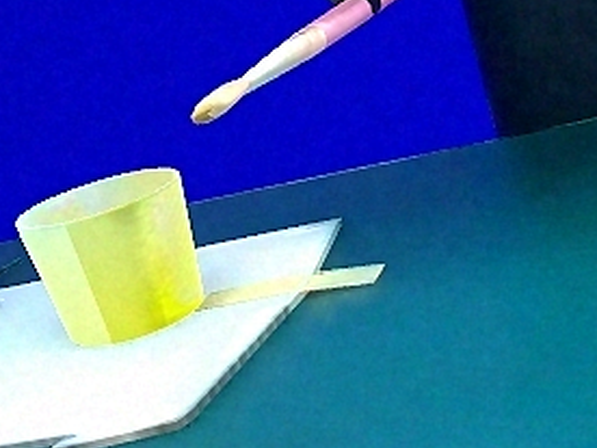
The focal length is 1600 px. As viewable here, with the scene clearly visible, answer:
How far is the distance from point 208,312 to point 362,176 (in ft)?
0.569

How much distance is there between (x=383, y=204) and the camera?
0.675 meters

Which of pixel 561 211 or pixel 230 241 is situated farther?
pixel 230 241

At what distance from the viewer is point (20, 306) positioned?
2.205ft

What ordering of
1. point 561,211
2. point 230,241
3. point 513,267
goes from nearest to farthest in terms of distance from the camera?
point 513,267, point 561,211, point 230,241

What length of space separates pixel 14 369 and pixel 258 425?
14.8cm

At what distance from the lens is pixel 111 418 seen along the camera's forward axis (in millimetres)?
503

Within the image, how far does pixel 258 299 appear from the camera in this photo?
58.1cm

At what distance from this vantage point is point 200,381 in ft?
1.679

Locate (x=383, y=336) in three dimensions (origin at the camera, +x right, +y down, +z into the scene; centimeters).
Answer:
(2.7, 3.6, 51.3)

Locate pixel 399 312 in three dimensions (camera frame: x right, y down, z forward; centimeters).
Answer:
(3.3, 3.0, 53.2)

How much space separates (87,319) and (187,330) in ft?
0.119

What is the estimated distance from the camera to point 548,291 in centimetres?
50.8

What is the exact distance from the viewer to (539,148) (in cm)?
69.1

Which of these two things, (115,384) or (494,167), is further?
(494,167)

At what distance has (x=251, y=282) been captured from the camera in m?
0.605

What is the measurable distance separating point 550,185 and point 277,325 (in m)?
0.140
